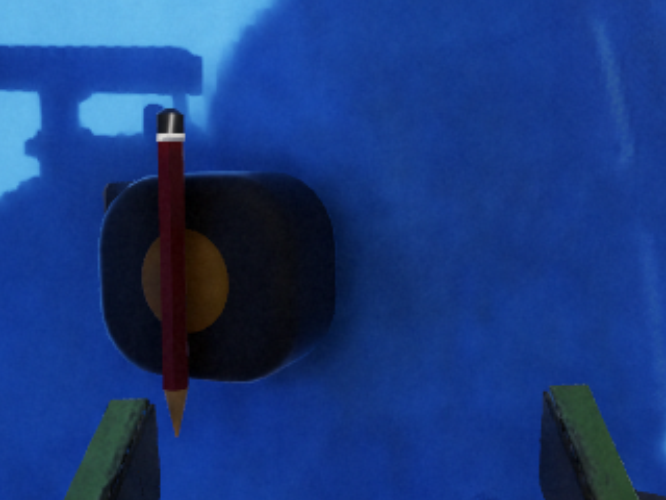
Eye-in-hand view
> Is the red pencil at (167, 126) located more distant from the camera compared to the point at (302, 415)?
no
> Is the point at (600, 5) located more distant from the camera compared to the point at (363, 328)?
no
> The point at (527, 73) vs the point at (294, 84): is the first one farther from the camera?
no
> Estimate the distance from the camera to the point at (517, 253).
It's 215 millimeters away.
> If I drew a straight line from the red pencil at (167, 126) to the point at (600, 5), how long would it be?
About 122 millimeters, straight-line.
